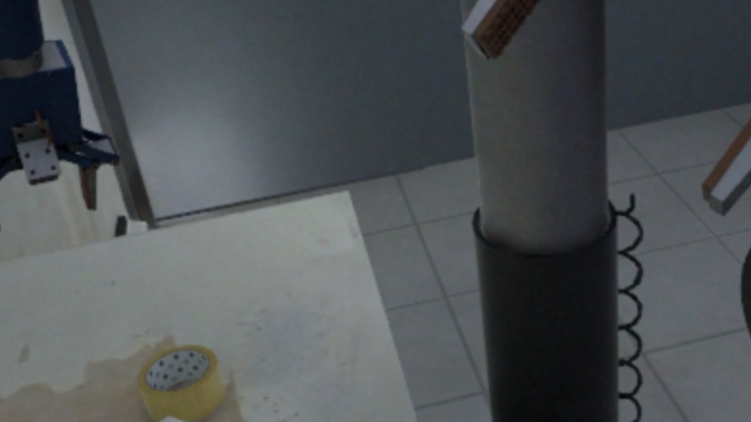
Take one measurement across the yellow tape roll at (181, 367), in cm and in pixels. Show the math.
Actual span: about 9.6 cm
Edge pixels: (142, 398), (221, 372)
Span in the image = sqrt((221 - 142)^2 + (398 - 372)^2) = 83 px
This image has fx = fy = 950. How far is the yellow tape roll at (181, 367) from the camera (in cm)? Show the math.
Depth = focal length * actual span / span in the image = 950 * 9.6 / 83 = 109.9 cm
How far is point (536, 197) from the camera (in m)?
0.950
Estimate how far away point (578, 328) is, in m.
1.027
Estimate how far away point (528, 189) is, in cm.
94.7
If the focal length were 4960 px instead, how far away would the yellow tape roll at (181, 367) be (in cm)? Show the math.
Depth = focal length * actual span / span in the image = 4960 * 9.6 / 83 = 573.7 cm
